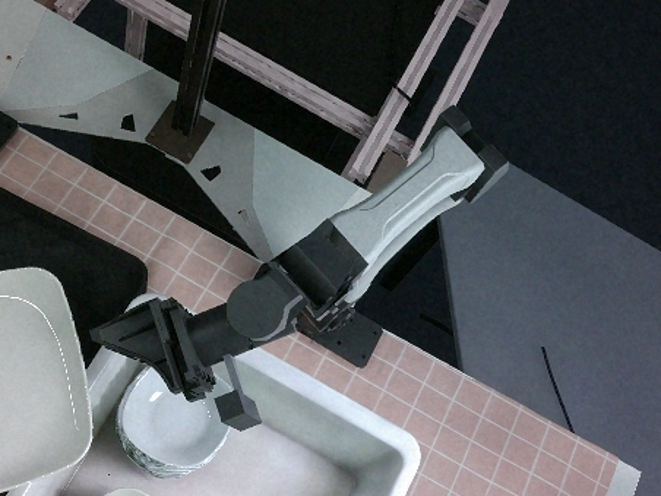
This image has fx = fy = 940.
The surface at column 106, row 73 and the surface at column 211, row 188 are 0.24 metres apart.
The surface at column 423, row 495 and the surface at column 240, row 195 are 0.50 metres apart.
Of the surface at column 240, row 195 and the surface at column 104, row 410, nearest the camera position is the surface at column 104, row 410.
